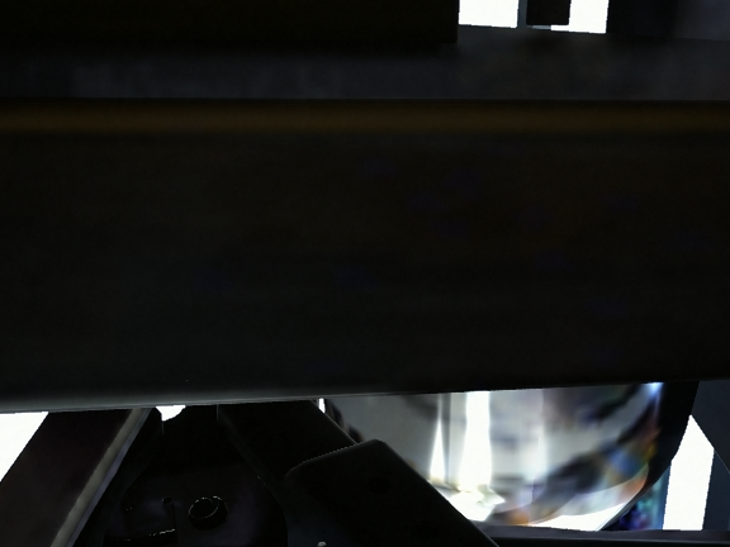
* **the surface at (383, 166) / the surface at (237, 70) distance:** 2 centimetres
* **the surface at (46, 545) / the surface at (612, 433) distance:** 8 centimetres
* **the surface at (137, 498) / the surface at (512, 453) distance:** 5 centimetres
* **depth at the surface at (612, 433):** 13 centimetres
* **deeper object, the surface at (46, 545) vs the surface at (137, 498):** the surface at (137, 498)
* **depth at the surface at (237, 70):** 6 centimetres
